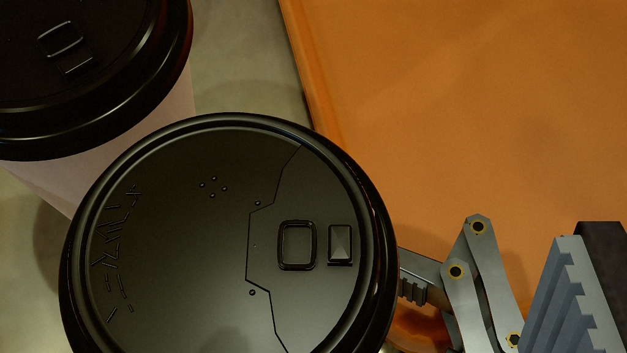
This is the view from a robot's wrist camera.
(1) What's the distance from my viewpoint to the point at x=10, y=45? Roughly is fine. Don't use digits.
Solution: twenty centimetres
(2) How much extra distance from the camera does the point at x=428, y=298 have compared with the point at x=48, y=182? Roughly is fine. Don't use digits.
Solution: four centimetres
(3) Which lies at the greater depth: the point at x=218, y=24 or the point at x=421, y=260?
Solution: the point at x=218, y=24
(4) In terms of depth, which comes first from the camera: the point at x=41, y=336 or the point at x=79, y=296?
Solution: the point at x=79, y=296
